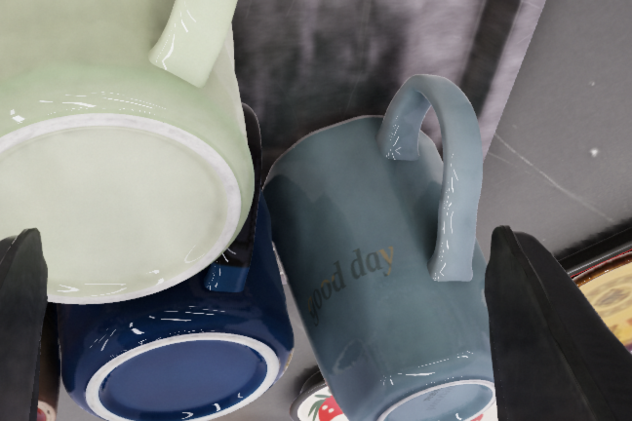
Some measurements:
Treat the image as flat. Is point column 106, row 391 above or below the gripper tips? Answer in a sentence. In the image, point column 106, row 391 is below the gripper tips.
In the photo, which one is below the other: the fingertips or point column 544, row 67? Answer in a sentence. In the photo, the fingertips are below point column 544, row 67.
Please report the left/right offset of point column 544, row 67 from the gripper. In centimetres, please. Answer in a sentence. The lateral move that lines the hand up with point column 544, row 67 is 11.8 centimetres to the right.
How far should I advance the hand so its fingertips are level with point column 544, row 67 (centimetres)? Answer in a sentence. The forward offset of point column 544, row 67 from the gripper's fingertips along the tool axis is 16.9 centimetres.
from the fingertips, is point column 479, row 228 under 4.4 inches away nope
